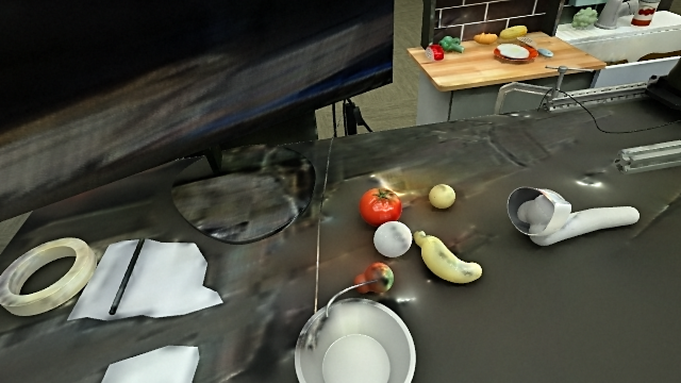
Of pixel [284, 192] and the paper at [166, 276], which has the smaller depth?
a: pixel [284, 192] b: the paper at [166, 276]

b

Say which is nearer to the lens: the pen at [133, 262] or the bowl at [376, 335].
a: the pen b: the bowl

b

Work out how far the cream tape roll at [60, 288] is from the camera's viewpoint.
a: 10.6 inches b: 6.4 inches c: 3.9 inches d: 17.6 inches

d

